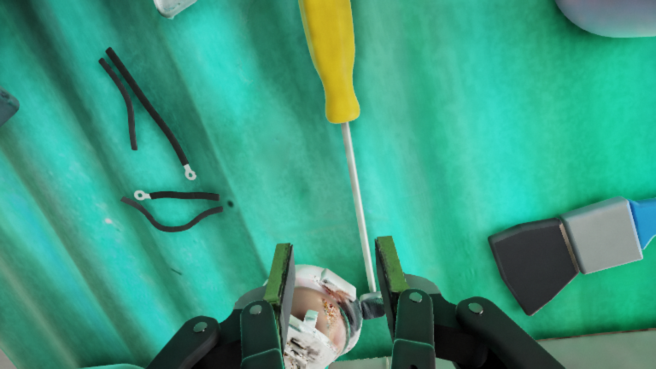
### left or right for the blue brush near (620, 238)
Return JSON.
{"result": "right"}

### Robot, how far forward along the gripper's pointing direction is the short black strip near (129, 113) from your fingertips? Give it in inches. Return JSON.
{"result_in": 4.7}

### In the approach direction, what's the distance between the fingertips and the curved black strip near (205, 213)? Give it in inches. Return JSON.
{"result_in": 4.0}

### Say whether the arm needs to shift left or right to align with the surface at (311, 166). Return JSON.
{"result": "left"}

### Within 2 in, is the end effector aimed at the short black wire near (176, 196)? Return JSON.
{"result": false}

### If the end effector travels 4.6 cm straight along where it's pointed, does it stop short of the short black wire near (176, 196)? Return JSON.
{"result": true}

